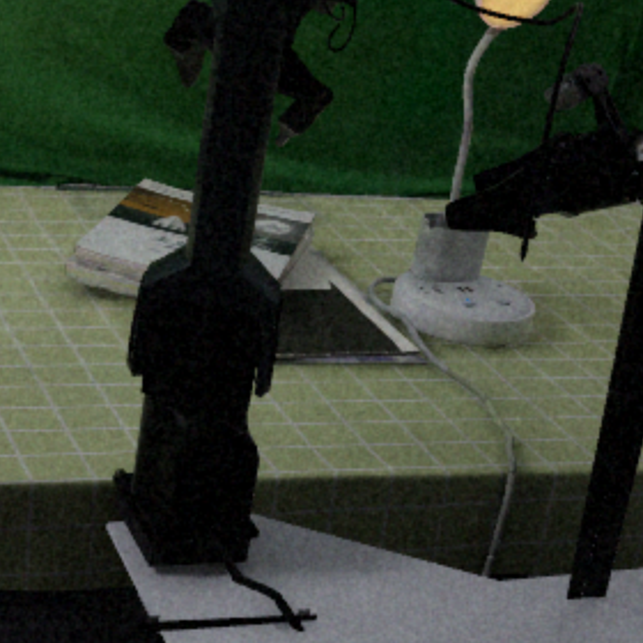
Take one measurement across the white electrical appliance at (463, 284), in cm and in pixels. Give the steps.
Actual size ≈ 12.9 cm
Edge pixels: (411, 263), (534, 314)
Size in the image = √((534 − 411)² + (314 − 263)²) = 133 px
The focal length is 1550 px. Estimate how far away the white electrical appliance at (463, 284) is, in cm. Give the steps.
Depth = focal length × actual size ÷ size in the image = 1550 × 12.9 ÷ 133 = 150.3 cm
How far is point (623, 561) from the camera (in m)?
1.290
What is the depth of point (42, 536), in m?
1.133
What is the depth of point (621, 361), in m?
1.013
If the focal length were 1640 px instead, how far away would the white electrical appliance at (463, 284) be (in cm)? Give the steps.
Depth = focal length × actual size ÷ size in the image = 1640 × 12.9 ÷ 133 = 159.1 cm
